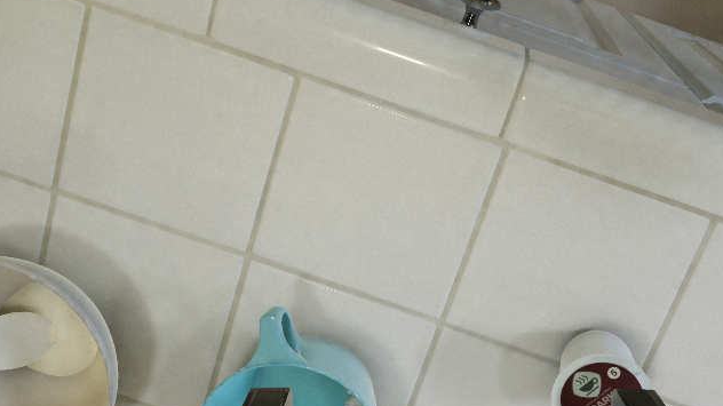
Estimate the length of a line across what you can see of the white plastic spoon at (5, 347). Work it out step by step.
Actual size ≈ 3.1 cm
Opposite edges: (2, 315), (8, 369)
Size in the image = √((8 - 2)² + (369 - 315)²) = 54 px
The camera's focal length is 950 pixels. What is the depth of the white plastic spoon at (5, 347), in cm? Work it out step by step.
Distance = focal length × actual size / size in the image = 950 × 3.1 / 54 = 54.5 cm
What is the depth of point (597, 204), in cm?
48.7
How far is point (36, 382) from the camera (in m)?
0.55
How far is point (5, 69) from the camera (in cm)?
50.1
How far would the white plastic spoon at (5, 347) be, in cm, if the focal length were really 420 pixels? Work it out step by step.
Distance = focal length × actual size / size in the image = 420 × 3.1 / 54 = 24.1 cm
